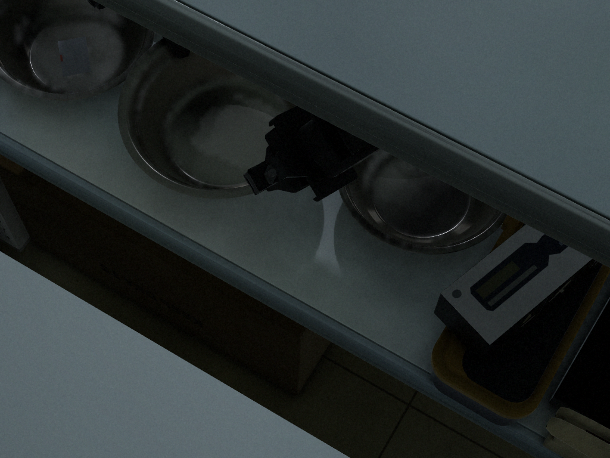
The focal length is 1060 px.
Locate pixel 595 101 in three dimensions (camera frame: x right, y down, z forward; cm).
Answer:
(22.2, -9.7, 80.5)

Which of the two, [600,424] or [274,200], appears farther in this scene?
[274,200]

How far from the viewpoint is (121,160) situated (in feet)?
4.338

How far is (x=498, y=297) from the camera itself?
111.0 centimetres

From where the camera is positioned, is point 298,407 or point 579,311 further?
point 298,407

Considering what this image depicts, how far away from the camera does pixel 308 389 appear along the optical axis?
65.23 inches

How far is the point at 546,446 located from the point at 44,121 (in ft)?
2.396

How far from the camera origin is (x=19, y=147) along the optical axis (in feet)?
4.355

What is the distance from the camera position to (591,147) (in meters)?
0.787

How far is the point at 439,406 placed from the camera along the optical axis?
165.0cm

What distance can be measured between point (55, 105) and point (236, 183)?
0.267 metres

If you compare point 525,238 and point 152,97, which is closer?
point 525,238

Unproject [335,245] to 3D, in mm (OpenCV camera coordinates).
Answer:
(36, 20, 1278)

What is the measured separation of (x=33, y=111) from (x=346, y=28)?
0.645m

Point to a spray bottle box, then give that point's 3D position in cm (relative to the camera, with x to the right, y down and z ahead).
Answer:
(488, 301), at (19.2, 7.6, 110.8)

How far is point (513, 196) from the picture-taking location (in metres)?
0.788

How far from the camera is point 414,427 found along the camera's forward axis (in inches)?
64.32

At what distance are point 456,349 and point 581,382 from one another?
15.5 cm
